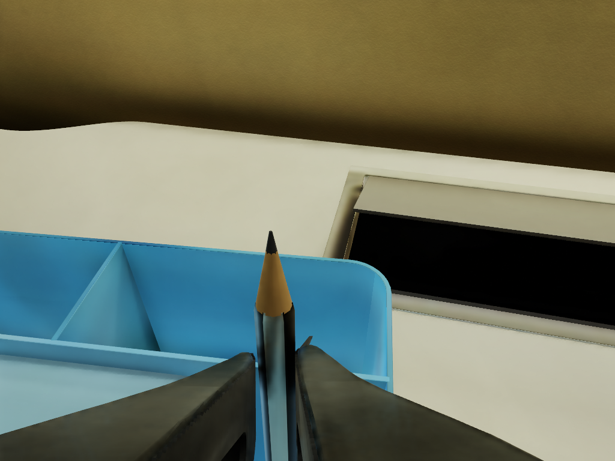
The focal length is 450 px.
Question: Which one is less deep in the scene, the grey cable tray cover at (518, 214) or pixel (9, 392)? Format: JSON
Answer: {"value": "pixel (9, 392)"}

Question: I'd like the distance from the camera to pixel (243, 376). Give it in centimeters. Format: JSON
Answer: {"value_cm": 7.3}

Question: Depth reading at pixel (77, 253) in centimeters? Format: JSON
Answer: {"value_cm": 16.8}

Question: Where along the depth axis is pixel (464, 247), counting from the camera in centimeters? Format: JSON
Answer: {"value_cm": 42.4}

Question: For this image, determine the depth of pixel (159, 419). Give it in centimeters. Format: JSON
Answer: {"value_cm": 4.4}

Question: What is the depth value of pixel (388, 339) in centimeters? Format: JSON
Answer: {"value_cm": 12.8}

